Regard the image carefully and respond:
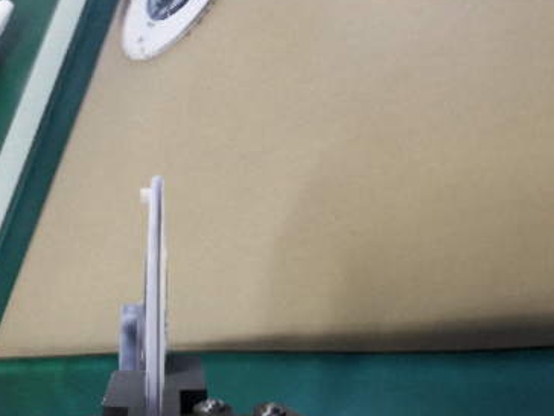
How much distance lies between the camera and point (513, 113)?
0.294 m

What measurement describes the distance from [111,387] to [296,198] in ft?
0.615

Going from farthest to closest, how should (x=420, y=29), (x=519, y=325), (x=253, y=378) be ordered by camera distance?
(x=420, y=29) → (x=253, y=378) → (x=519, y=325)

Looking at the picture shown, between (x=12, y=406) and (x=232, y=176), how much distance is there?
158 mm

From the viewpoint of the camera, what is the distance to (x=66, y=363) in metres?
0.391

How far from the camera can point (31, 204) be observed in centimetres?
49.3

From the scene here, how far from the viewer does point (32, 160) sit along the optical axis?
1.706 ft

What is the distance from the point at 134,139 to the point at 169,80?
0.121 feet

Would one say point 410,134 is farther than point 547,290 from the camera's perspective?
Yes

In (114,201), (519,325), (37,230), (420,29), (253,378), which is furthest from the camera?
(37,230)

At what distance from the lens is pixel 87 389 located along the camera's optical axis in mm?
371

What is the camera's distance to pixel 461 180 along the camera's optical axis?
0.293 metres

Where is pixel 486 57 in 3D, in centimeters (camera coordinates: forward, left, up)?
(31.5, -7.3, 5.3)

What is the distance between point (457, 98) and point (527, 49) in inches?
1.08

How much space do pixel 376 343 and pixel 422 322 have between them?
0.017m

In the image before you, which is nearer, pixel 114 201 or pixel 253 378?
pixel 253 378

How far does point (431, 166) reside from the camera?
30.5cm

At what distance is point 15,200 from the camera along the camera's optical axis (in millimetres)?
509

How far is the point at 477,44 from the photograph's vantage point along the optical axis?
32.1 centimetres

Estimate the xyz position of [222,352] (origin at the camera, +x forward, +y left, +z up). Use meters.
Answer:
(0.328, 0.021, -0.056)

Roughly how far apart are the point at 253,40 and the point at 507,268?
0.653 feet

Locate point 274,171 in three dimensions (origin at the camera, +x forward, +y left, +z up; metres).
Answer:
(0.358, 0.001, 0.015)

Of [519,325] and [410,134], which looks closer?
[519,325]
